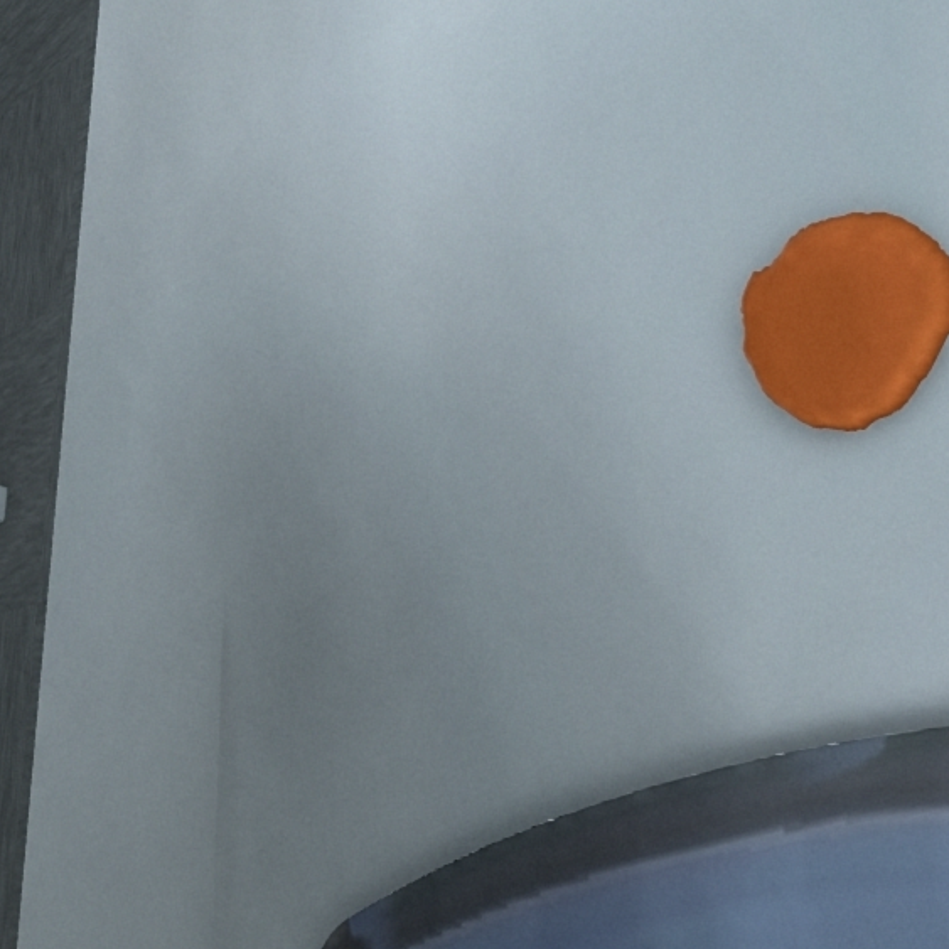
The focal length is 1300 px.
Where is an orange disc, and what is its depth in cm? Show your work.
Location: (833, 368)
Edges: (780, 406), (913, 224)
Apparent span = sqrt((913 - 780)^2 + (406 - 224)^2) = 225 px
Physical span ≈ 4.4 cm
Depth = focal length * physical span / apparent span = 1300 * 4.4 / 225 = 25.4 cm
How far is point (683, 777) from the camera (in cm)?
25.5
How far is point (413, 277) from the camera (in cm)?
35.9
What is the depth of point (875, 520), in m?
0.246
